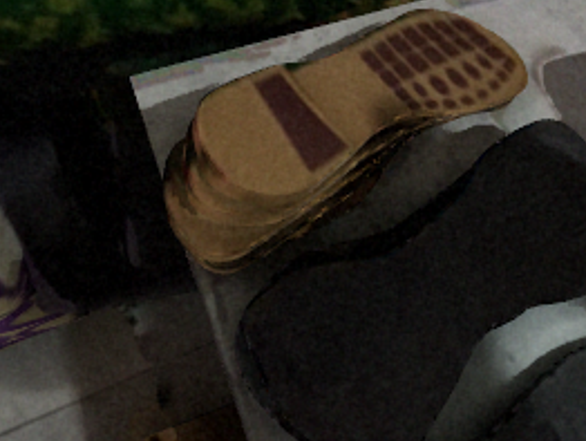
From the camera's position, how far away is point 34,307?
1.934 ft

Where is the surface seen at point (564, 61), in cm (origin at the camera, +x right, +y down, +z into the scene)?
(21.0, -12.3, 32.4)

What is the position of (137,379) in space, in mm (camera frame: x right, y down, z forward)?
(-264, 265, 892)

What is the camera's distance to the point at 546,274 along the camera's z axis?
22.0 cm

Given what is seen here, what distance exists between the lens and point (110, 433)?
0.865 m

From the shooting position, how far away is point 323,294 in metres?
0.212

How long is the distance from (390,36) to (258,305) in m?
0.170

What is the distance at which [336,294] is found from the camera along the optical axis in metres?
0.212

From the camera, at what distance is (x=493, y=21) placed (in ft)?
1.074

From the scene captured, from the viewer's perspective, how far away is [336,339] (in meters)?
0.206

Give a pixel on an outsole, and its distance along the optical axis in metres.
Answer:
(513, 254), 0.222 metres

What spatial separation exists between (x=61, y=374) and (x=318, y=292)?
812 millimetres

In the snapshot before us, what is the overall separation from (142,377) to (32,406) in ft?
0.571

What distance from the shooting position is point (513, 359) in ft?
0.831

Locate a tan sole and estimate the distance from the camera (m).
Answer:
[267,130], 0.192 m
